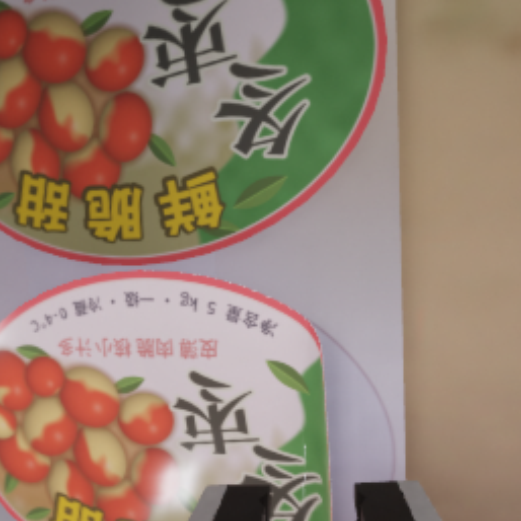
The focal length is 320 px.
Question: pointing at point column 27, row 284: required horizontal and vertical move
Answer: Shift it 10.4 cm left and 5.4 cm up.

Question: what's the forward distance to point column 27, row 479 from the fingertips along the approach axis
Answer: Looks like 4.7 cm.

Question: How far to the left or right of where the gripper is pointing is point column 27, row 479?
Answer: Something like 11.1 cm left.

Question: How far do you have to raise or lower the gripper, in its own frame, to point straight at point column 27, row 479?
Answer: The gripper should go 2.1 cm down.

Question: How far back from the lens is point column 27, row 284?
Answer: It's roughly 11.8 cm from the lens.

